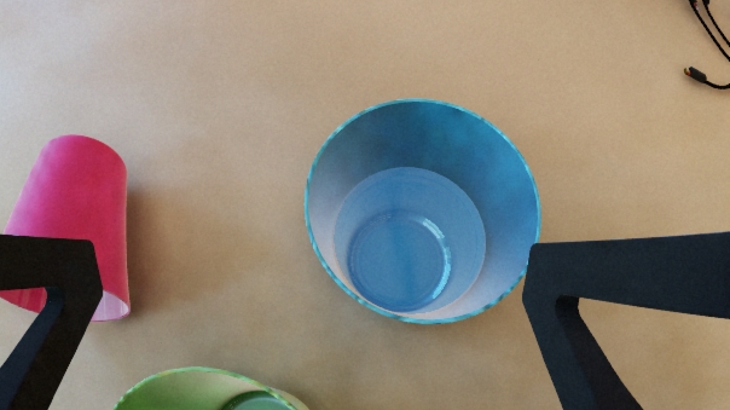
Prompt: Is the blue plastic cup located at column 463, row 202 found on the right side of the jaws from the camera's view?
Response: Yes

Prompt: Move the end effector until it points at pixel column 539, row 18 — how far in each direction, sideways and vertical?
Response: Before approaching pixel column 539, row 18, the arm must first move 17.0 centimetres to the right and 11.0 centimetres up.

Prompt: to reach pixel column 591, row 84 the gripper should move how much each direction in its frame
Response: In the end effector's own frame, reaching pixel column 591, row 84 takes a move of 19.5 centimetres to the right, 5.6 centimetres up and 18.6 centimetres forward.

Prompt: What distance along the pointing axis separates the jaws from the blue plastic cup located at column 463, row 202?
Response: The forward distance from the fingertips along the tool axis to the blue plastic cup located at column 463, row 202 is 8.7 centimetres.

